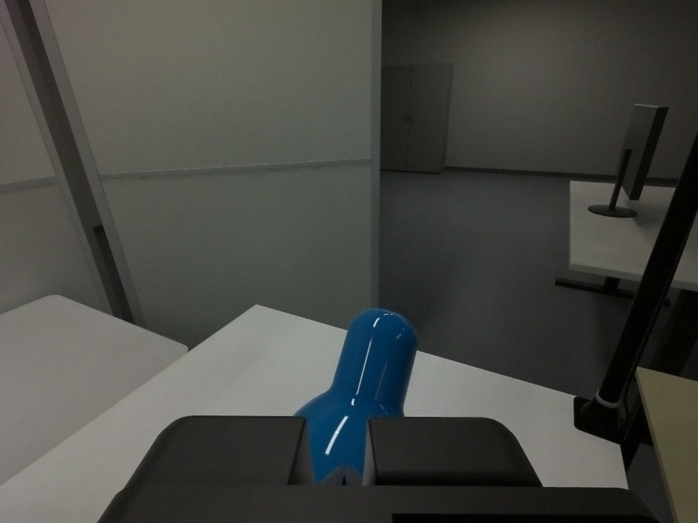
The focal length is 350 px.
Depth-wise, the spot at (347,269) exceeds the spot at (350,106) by 24.8 cm.
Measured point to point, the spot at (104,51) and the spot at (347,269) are 103.0 cm apart.
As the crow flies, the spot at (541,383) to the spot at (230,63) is 185.7 cm.
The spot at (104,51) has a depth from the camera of 99.3 cm.
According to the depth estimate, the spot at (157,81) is 104.8 cm from the camera.
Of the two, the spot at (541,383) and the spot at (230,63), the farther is the spot at (541,383).
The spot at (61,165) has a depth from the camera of 107.2 cm.
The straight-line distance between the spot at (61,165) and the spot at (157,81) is 39.2 cm.
